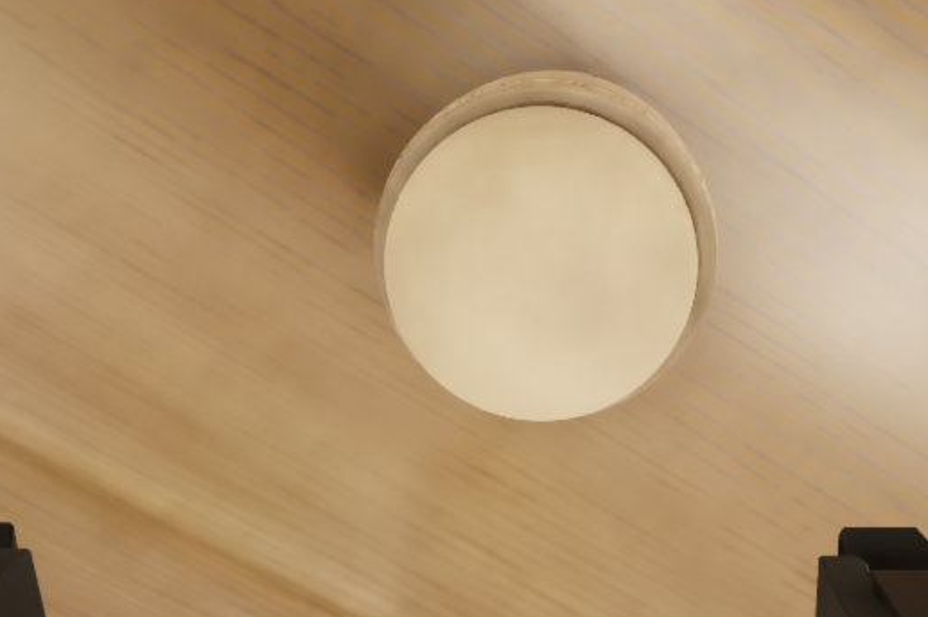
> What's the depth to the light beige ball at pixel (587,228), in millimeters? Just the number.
119
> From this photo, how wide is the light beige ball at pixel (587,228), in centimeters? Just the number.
3.9
